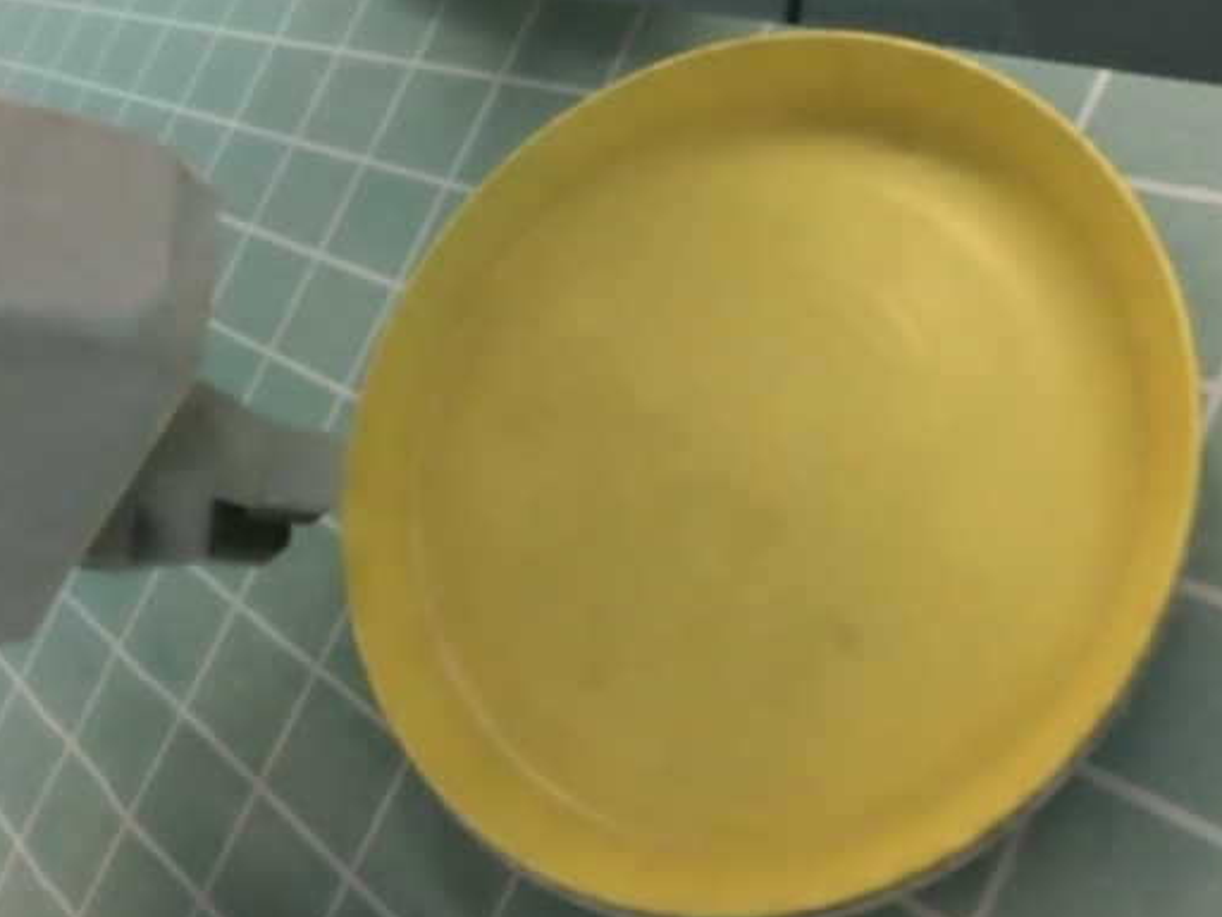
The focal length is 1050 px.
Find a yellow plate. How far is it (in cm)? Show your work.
Position in the image: (788, 352)
Opposite edges: (445, 802), (1097, 149)
Span in pixels = √((1097 − 445)² + (802 − 149)²) = 923 px
Real span ≈ 18.6 cm
Distance = focal length × real span ÷ span in pixels = 1050 × 18.6 ÷ 923 = 21.2 cm
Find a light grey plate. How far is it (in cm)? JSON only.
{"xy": [1072, 760], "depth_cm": 16.9}
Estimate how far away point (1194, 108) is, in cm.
22.9
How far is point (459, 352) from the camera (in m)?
0.281
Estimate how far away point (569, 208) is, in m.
0.274
